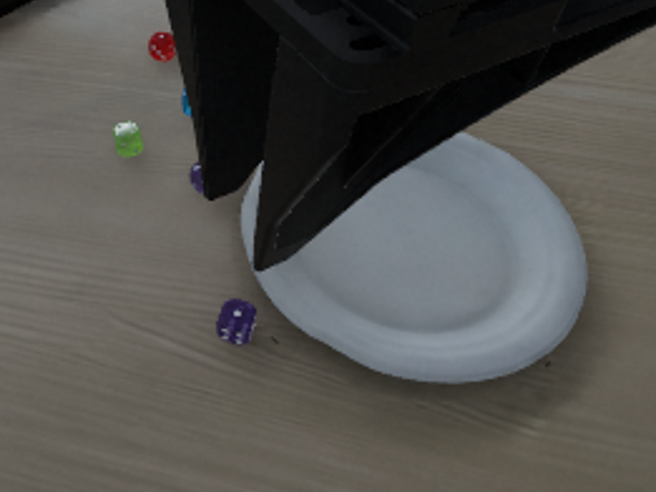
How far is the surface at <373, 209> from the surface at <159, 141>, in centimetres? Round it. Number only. 12
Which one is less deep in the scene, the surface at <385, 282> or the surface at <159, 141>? surface at <385, 282>
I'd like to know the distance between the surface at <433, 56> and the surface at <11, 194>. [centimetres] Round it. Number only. 24
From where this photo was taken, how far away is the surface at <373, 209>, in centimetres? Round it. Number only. 28
